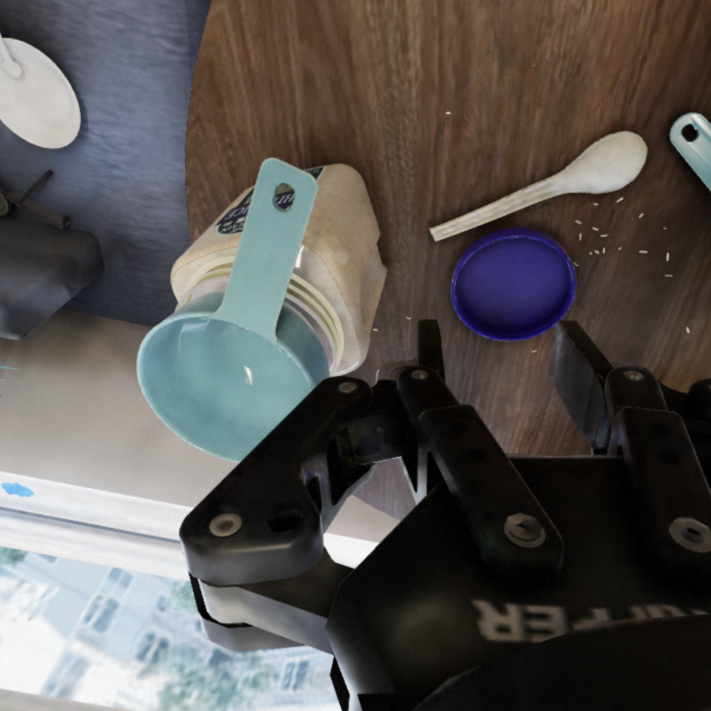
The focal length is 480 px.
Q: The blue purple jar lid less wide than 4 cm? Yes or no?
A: No.
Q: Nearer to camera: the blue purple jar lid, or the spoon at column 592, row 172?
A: The spoon.
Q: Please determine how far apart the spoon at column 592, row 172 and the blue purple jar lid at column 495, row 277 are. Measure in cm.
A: 9.9 cm.
